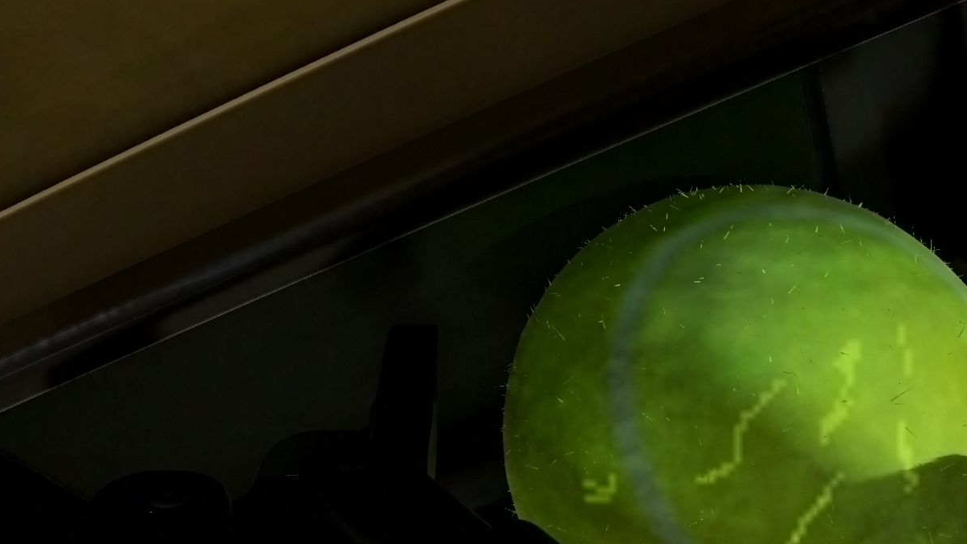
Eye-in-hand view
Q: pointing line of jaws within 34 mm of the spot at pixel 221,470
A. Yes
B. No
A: B
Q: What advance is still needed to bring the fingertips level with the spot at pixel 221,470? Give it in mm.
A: 7 mm
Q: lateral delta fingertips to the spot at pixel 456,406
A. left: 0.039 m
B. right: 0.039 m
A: A
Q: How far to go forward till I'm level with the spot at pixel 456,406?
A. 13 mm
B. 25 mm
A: A
